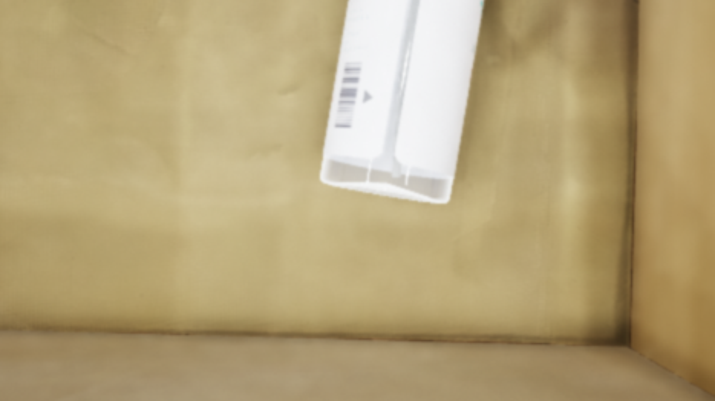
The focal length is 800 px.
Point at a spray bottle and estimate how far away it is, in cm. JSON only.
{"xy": [409, 35], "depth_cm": 21.8}
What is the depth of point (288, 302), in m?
0.258
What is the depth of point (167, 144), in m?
0.258
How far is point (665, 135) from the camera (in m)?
0.225
